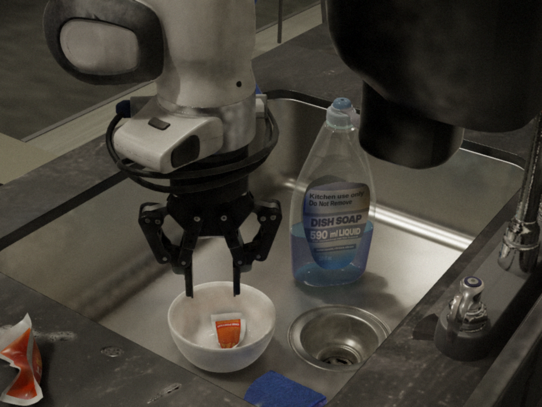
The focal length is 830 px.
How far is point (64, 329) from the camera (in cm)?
72.4
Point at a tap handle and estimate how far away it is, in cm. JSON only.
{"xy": [467, 295], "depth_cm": 66.4}
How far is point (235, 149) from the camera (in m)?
0.733
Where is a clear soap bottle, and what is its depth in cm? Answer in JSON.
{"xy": [324, 229], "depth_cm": 98.1}
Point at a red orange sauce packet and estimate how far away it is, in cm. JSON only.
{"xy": [230, 334], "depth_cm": 92.9}
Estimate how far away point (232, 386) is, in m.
0.876
